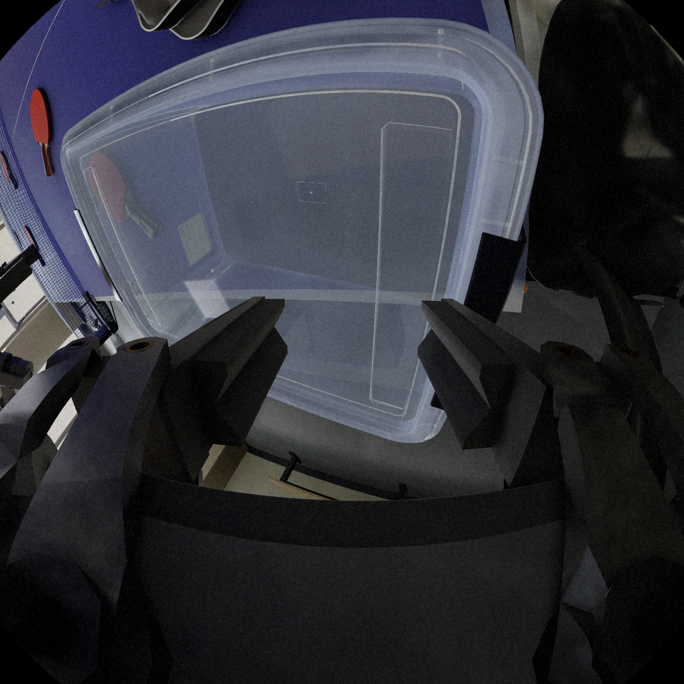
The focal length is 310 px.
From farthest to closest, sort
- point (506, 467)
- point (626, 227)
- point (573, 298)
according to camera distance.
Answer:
point (573, 298) → point (626, 227) → point (506, 467)

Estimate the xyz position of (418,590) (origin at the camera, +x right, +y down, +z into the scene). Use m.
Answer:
(0.005, 0.017, 0.016)

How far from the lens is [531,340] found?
116.6cm

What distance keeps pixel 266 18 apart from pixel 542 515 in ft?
1.283

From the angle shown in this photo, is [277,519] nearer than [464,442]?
Yes

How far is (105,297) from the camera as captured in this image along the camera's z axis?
2.735ft

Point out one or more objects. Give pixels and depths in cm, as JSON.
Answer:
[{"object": "ping pong net", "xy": [105, 332], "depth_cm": 98.7}, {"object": "table tennis paddle", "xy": [51, 172], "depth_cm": 45.6}]

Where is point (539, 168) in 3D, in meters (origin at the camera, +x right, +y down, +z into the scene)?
(0.178, -0.157, 0.203)

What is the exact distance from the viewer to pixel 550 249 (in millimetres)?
249

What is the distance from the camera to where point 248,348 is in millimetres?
69

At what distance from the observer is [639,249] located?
19.1cm

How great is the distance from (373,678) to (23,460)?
13.0 centimetres

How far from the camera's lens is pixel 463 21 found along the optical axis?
5.37 inches

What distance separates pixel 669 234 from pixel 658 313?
1.148 metres

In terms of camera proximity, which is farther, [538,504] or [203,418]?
[203,418]

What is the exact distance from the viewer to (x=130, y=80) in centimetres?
25.6

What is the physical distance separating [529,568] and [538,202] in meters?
0.304

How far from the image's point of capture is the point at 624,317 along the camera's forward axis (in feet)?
0.566
